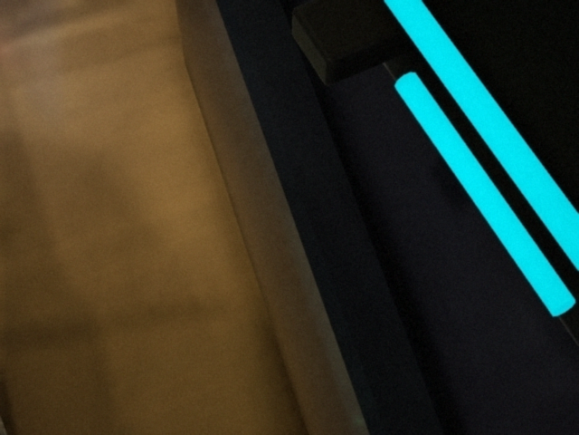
camera-nearest of pixel x=472, y=258 and pixel x=18, y=274: Pixel x=472, y=258
pixel x=416, y=323 observed depth: 0.305 m
distant one of pixel x=455, y=2, pixel x=102, y=407: Pixel x=102, y=407
range to pixel x=518, y=331: 0.278 m
distance between pixel x=416, y=323 and pixel x=102, y=407: 0.186 m
